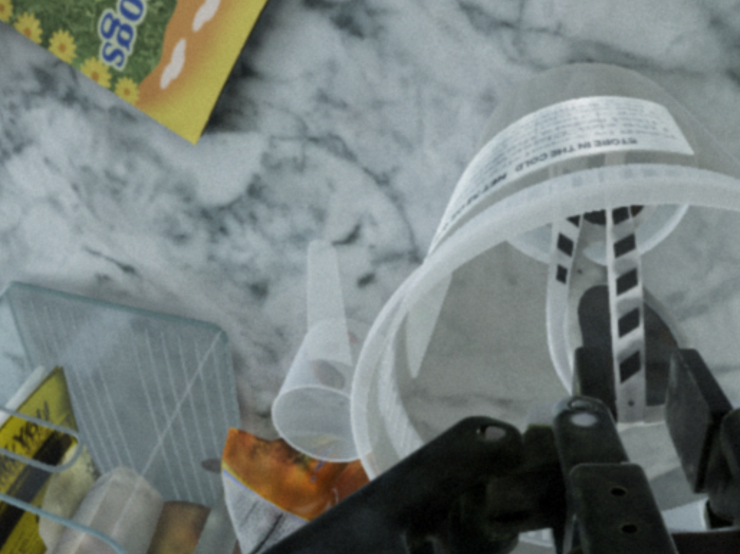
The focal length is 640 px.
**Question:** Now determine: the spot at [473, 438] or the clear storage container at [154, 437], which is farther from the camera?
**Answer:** the clear storage container at [154, 437]

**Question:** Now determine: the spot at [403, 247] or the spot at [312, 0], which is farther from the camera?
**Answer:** the spot at [403, 247]

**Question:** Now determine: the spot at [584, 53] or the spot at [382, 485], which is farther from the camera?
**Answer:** the spot at [584, 53]

